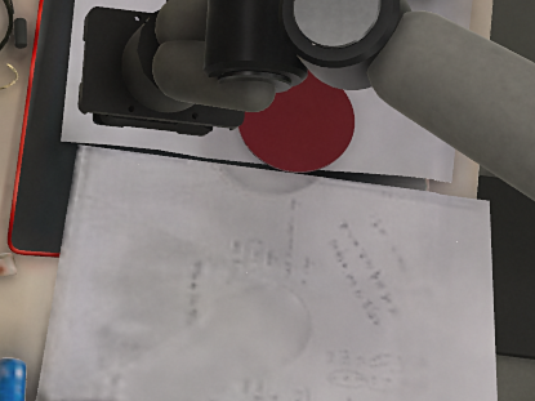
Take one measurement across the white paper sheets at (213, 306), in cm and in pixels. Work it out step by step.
Real size ≈ 31.5 cm
Edge pixels: (55, 281), (494, 352)
Size in the image = sqrt((494 - 55)^2 + (352 - 281)^2) = 445 px
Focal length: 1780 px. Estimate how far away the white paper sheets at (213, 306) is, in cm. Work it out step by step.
Distance = focal length * real size / size in the image = 1780 * 31.5 / 445 = 126.0 cm
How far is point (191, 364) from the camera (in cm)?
125.2
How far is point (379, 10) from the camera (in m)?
0.916
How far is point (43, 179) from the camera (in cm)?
130.1
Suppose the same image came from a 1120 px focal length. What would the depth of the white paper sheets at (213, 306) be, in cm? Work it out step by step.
Distance = focal length * real size / size in the image = 1120 * 31.5 / 445 = 79.3 cm
